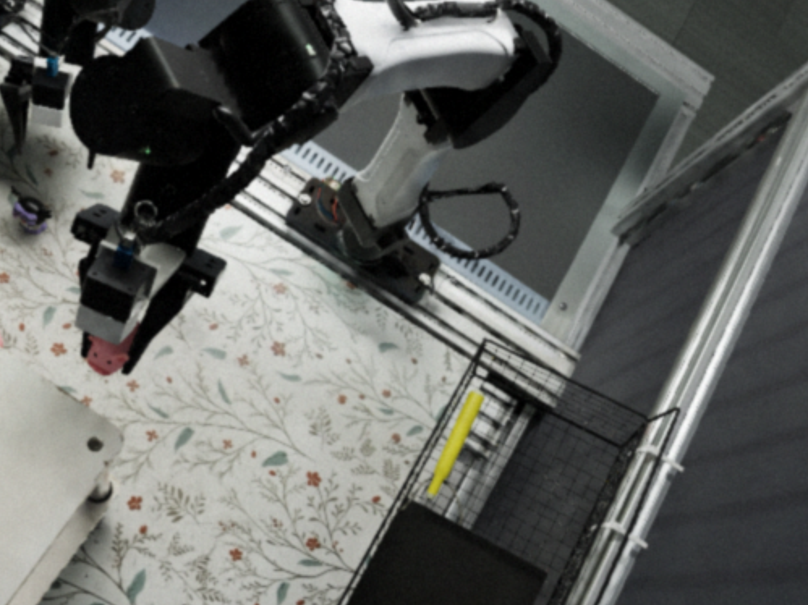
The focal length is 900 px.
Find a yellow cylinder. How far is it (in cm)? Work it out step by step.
Position in the image: (462, 431)
Edge pixels: (428, 499), (479, 390)
Size in pixels = sqrt((479 - 428)^2 + (499 - 390)^2) = 120 px
Actual size: about 11.3 cm
Distance from the camera = focal length * actual size / size in pixels = 900 * 11.3 / 120 = 84.8 cm
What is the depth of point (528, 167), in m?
1.24
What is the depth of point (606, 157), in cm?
127.4
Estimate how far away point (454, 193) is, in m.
1.10
